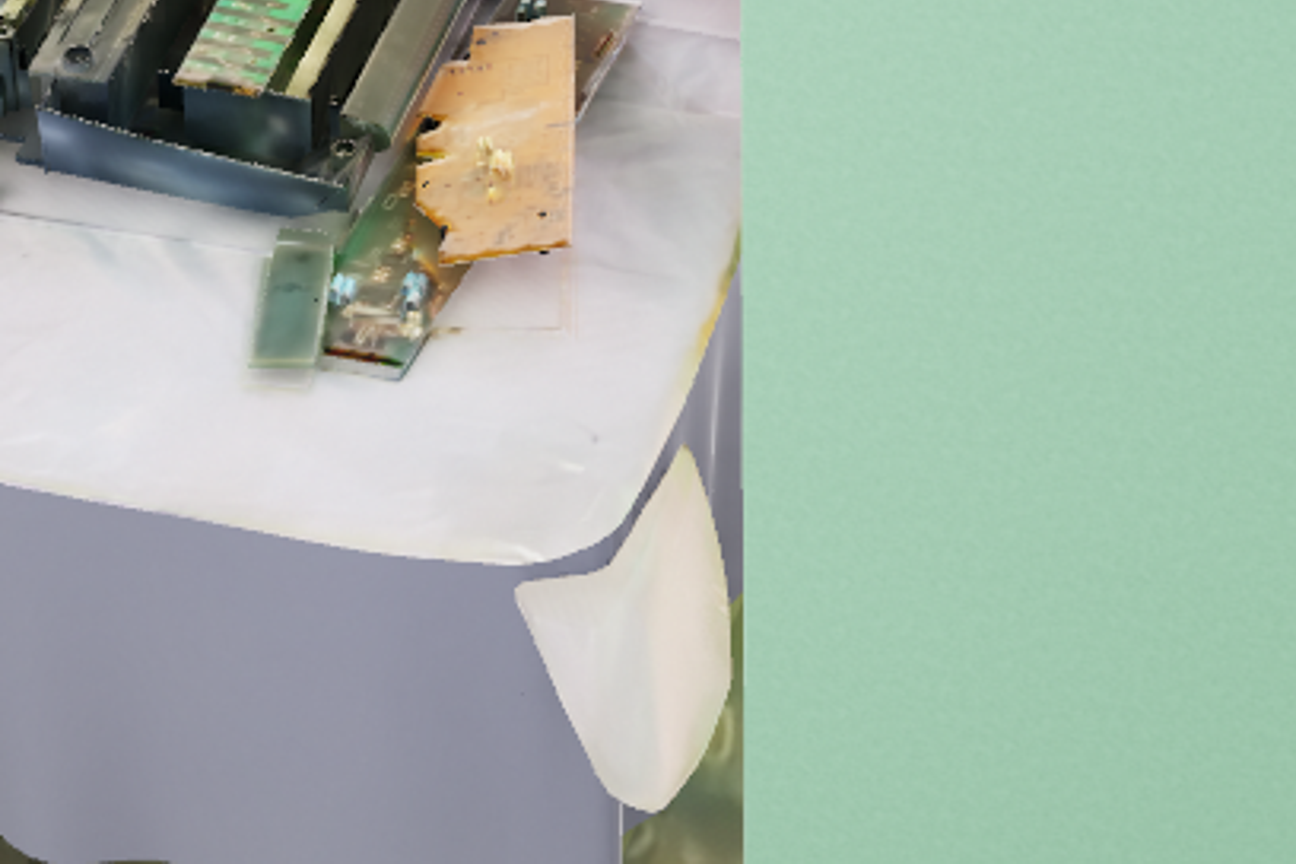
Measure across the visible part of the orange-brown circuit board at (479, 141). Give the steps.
Actual size ≈ 8.4 cm
Endpoints: (416, 141), (570, 141)
Apparent size = 570 − 416 = 154 px
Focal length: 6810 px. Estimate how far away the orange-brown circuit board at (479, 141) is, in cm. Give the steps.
Depth = focal length × actual size / apparent size = 6810 × 8.4 / 154 = 371.5 cm
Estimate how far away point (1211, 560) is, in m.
2.442
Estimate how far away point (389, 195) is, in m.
3.567
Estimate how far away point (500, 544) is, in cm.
334.9
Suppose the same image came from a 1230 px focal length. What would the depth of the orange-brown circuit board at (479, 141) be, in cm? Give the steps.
Depth = focal length × actual size / apparent size = 1230 × 8.4 / 154 = 67.1 cm
